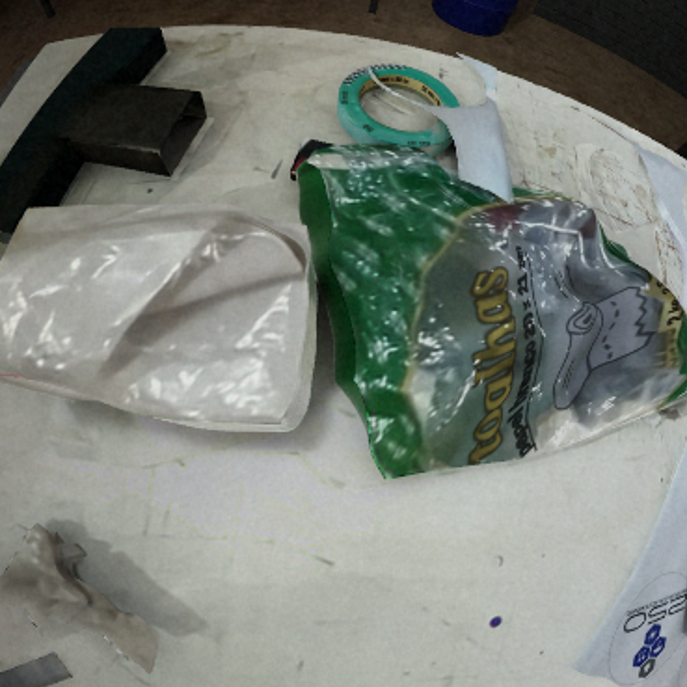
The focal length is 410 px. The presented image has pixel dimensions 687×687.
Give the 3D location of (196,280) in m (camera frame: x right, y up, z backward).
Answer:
(-0.066, 0.029, -0.175)

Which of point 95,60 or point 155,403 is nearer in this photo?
point 155,403

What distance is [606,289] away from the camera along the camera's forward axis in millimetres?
259

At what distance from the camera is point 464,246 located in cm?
23.8

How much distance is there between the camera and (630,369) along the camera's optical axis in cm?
26.0

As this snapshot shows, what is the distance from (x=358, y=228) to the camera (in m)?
0.25

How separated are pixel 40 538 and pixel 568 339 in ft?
1.24

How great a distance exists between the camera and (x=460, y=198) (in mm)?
252

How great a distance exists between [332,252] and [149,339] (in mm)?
120

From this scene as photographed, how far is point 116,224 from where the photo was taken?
0.18 m

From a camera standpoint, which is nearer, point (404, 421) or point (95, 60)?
point (404, 421)

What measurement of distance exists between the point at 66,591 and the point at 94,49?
1.530 ft

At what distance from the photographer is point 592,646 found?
9.14 inches

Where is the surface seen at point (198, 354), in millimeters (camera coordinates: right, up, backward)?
(-67, -5, -180)

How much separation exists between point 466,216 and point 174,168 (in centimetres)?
22.7

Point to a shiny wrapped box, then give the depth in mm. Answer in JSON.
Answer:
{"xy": [170, 323], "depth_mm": 175}

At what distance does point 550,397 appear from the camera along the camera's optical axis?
26.0 cm
